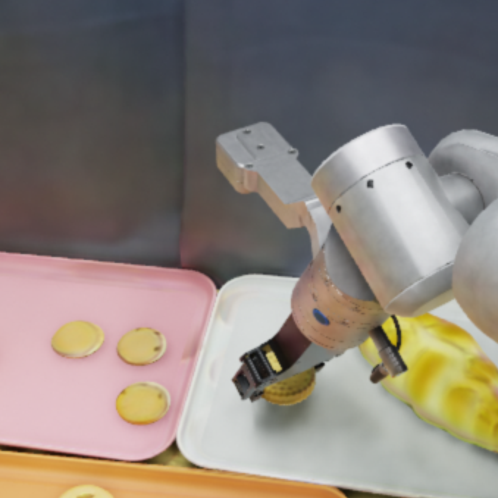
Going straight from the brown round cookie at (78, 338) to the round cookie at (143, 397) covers 3.6 inches.
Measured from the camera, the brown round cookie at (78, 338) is 31.6 inches away.
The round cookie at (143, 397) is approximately 1.7 inches in width.
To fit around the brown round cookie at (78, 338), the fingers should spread 1.8 inches.
